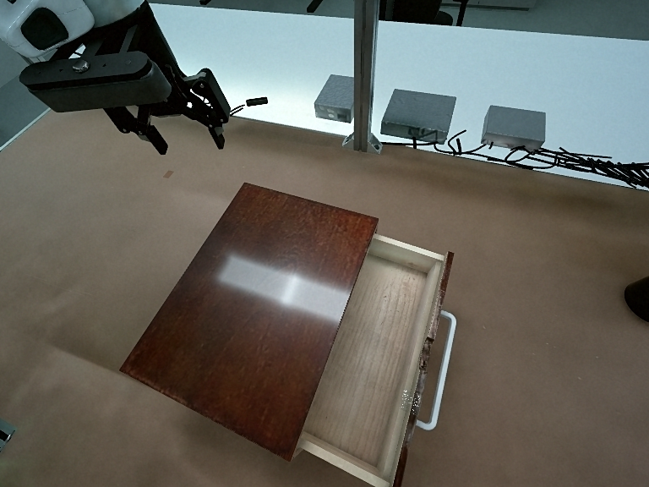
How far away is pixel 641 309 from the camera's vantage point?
1.750 ft

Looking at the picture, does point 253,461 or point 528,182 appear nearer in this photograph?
point 253,461

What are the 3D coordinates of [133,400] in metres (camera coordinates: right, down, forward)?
(-0.373, 0.307, 0.555)

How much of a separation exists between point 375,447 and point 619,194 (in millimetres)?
811

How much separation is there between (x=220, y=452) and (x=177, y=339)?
0.26 meters

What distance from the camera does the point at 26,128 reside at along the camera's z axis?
104.4 cm

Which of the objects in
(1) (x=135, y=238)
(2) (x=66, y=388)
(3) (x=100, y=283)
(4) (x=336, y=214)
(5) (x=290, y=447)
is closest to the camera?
(5) (x=290, y=447)

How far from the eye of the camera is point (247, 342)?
0.38 meters

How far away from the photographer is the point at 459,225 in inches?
26.83

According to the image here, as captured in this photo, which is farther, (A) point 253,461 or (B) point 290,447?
(A) point 253,461

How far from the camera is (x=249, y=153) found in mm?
866

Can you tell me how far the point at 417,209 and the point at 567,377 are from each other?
0.44 metres

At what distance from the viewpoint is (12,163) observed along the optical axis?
0.94m

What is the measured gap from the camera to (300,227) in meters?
0.47

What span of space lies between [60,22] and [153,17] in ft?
0.28

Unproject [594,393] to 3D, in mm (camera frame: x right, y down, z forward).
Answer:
(472, 262, 495)

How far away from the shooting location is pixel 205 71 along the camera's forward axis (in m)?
0.34
